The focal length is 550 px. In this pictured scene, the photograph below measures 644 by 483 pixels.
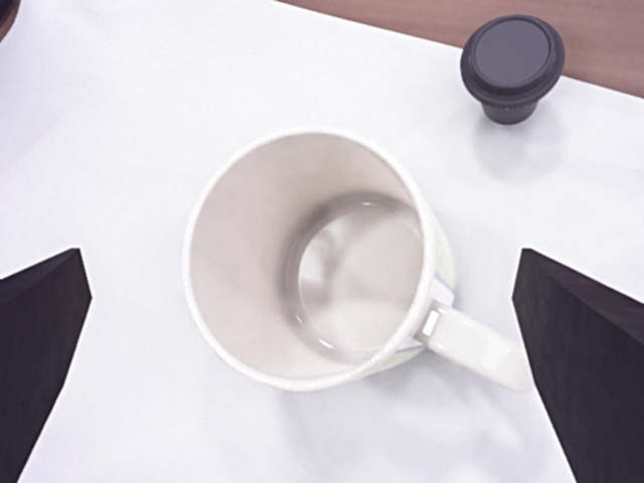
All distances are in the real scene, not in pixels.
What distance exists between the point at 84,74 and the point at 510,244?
0.803 feet

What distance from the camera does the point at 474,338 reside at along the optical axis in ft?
0.512

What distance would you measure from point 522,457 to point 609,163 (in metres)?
0.121

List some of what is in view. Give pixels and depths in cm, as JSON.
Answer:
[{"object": "small dark container", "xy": [506, 114], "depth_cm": 22.3}, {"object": "coffee cup", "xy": [288, 274], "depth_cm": 24.4}]

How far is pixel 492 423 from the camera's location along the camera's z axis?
0.216 m

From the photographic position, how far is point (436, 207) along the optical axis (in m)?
0.241

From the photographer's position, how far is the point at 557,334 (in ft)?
0.252

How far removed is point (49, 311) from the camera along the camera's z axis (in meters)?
0.080

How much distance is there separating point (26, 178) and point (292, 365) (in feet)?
0.705

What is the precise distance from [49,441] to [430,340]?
21.0 centimetres

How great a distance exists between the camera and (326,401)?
0.779ft

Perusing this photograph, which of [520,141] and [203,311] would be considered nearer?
[203,311]

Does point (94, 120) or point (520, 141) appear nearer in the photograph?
point (520, 141)

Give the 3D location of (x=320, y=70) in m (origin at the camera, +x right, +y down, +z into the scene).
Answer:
(-0.001, -0.084, 0.273)

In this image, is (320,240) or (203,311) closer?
(203,311)

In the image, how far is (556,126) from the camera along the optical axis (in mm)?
232

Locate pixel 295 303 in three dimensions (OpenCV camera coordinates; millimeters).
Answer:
(-12, 27, 241)

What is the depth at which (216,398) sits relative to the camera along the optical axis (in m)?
0.252
